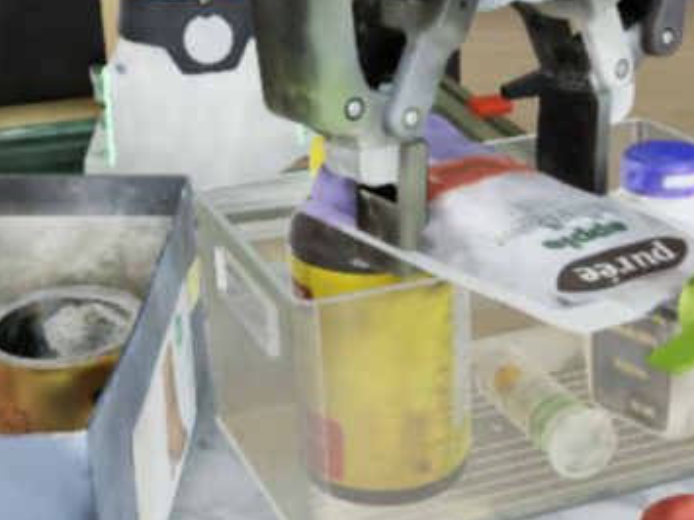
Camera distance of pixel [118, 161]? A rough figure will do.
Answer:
Roughly 1.00 m.
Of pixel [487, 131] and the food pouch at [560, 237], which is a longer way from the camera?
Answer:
Pixel [487, 131] is the farther one.
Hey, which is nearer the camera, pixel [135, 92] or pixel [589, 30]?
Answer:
Pixel [589, 30] is in front.
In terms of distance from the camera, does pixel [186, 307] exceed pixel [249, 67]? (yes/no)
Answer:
no
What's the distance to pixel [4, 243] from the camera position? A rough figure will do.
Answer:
About 0.71 m.
